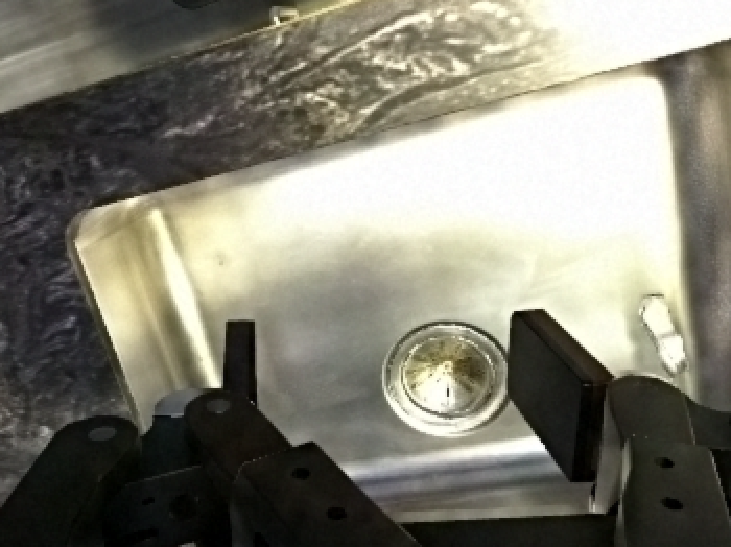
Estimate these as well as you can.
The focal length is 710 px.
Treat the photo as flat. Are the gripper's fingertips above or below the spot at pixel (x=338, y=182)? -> Below
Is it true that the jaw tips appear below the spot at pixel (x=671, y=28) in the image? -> Yes
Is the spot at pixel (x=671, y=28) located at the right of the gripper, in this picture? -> Yes
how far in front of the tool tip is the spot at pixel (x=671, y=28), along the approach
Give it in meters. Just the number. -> 0.312
